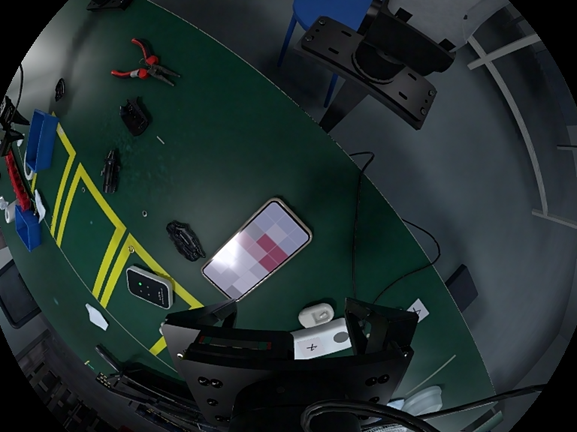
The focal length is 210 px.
Compared with the fingertips, the smartphone sits off to the side by 60 mm left.
Distance from the claw tips to the needle nose pliers is estimated at 405 mm.
From the hand's current position, the earbud case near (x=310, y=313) is to the right.
